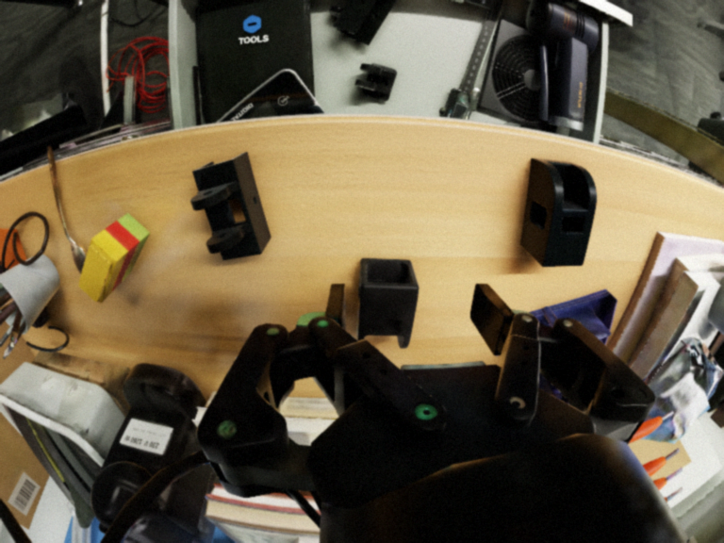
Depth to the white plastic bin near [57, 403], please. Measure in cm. 25.6cm.
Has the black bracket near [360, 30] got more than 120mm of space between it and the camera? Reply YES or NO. YES.
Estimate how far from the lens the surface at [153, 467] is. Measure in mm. 265mm.
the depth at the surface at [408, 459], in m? 0.064m.
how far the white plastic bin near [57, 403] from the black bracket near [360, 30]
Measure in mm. 599mm.
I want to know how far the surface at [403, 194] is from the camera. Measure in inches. 9.7in.
